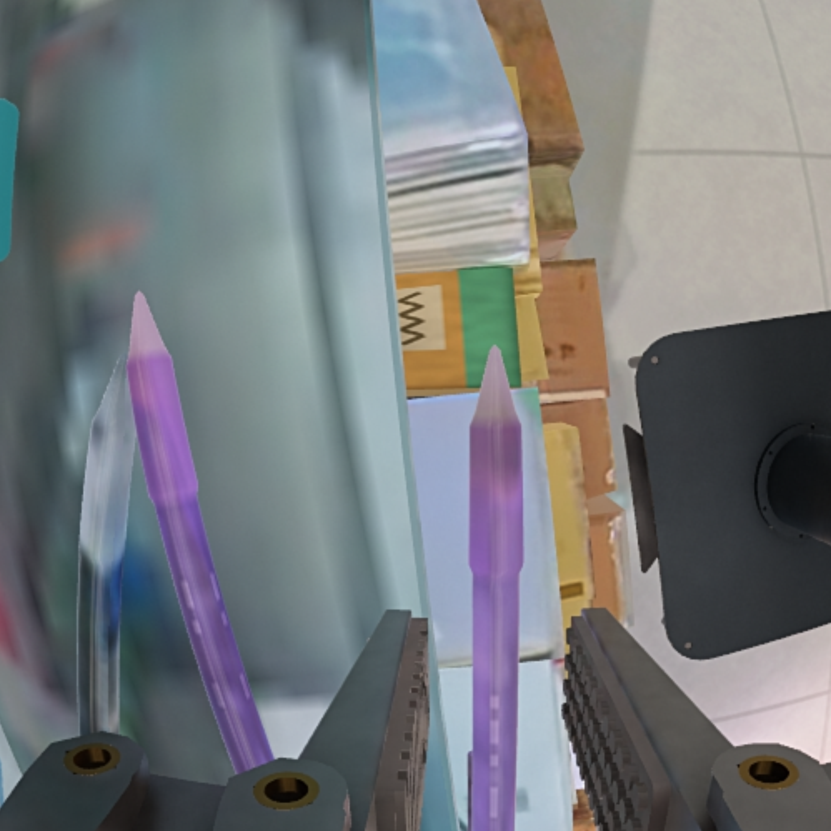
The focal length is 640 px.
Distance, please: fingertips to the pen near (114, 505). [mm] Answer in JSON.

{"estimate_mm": 87}

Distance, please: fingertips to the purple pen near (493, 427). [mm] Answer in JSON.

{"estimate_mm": 46}

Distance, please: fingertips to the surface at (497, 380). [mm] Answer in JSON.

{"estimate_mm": 56}

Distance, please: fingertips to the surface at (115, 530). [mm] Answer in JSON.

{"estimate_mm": 86}

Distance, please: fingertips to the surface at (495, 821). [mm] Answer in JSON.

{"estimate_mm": 49}

